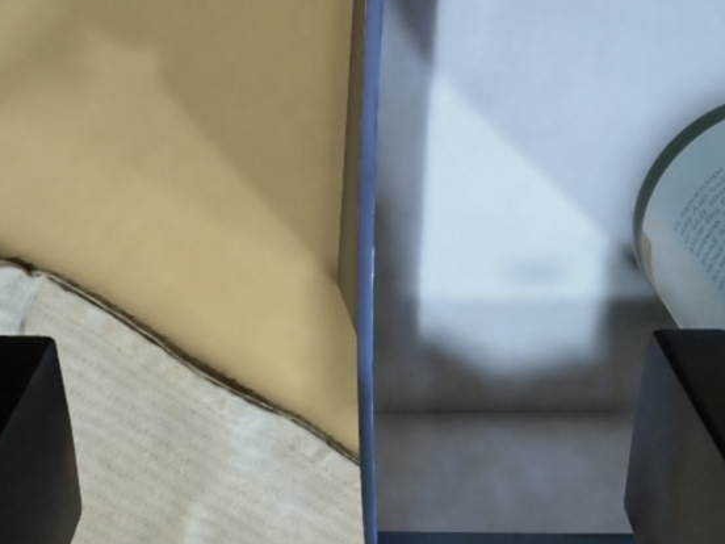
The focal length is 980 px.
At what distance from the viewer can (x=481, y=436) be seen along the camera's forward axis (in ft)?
0.716

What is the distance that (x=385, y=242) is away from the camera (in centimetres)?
20.6

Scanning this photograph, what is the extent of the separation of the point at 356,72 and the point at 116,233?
0.303 feet

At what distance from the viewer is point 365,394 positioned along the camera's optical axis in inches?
6.25

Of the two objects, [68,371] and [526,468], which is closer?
[526,468]

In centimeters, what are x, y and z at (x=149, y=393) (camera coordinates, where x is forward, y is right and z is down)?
(32.4, -7.1, 4.1)

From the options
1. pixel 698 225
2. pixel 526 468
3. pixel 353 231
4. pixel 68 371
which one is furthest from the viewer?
pixel 68 371

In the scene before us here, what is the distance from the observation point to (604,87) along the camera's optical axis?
0.633 feet

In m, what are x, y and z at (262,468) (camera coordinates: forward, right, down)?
(0.343, -0.036, 0.069)

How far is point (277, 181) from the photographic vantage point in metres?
0.316

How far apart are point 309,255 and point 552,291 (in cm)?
12.9

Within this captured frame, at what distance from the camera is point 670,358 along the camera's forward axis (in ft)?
0.285

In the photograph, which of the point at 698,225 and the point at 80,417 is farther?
the point at 80,417

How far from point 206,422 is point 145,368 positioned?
0.028 meters

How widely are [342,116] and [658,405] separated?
0.233m

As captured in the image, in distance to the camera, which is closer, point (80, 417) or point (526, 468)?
point (526, 468)

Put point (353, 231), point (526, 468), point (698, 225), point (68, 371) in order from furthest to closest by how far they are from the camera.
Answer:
point (68, 371) > point (353, 231) > point (526, 468) > point (698, 225)

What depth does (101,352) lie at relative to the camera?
0.318 meters

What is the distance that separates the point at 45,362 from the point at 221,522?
274mm

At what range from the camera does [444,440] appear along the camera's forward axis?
21.7cm

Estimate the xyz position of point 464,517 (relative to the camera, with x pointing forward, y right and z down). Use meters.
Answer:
(0.194, 0.020, 0.049)

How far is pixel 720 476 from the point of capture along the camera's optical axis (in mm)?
74

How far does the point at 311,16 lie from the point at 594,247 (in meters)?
0.133
